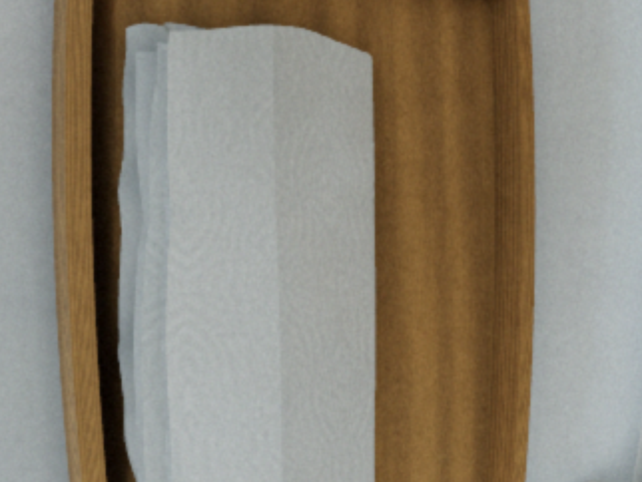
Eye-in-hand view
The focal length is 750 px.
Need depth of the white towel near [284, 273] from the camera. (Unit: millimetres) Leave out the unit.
248
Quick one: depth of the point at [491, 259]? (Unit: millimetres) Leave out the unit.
319
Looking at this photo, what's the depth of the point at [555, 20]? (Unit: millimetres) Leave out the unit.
348
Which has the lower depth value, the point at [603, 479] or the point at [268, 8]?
point at [268, 8]
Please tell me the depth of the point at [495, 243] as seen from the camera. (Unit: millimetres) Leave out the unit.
319
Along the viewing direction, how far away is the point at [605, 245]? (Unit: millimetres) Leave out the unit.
369
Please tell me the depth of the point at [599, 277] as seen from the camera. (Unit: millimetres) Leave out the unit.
368
